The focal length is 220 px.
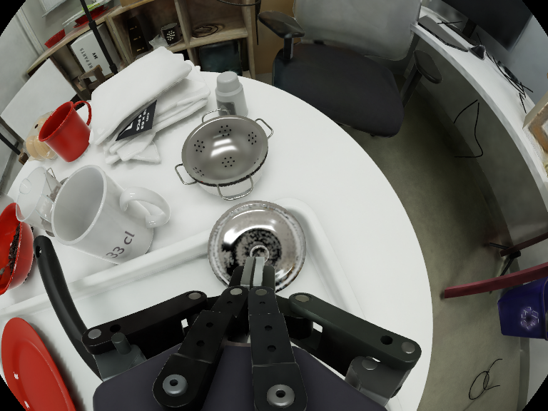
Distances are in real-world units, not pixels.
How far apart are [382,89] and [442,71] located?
1184 millimetres

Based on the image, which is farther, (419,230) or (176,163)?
(419,230)

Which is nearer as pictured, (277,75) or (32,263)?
(32,263)

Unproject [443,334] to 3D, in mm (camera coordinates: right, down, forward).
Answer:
(860, 654, 758)

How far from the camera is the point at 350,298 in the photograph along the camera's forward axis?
185mm

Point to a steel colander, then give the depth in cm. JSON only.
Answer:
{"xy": [218, 154], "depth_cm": 27.2}

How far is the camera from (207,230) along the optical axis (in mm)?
206

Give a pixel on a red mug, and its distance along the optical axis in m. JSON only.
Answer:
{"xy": [61, 139], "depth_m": 0.235}

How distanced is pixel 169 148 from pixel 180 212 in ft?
0.351

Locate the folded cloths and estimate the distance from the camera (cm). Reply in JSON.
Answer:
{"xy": [106, 103], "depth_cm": 25.2}

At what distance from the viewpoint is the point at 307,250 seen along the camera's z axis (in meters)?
0.230

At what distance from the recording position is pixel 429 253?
0.935 metres

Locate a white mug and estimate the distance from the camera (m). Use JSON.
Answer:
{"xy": [104, 206], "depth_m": 0.149}

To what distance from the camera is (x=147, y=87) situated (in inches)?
9.67

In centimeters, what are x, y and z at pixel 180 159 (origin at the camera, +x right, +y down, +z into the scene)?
(-12.9, -6.3, 28.2)

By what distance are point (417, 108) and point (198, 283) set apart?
6.157 ft

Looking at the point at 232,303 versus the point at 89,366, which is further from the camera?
the point at 89,366

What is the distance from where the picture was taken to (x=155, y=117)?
0.910 feet

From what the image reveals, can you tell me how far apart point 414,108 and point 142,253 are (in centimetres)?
188.9

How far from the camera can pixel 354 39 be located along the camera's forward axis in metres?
0.770

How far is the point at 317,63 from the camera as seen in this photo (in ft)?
2.429
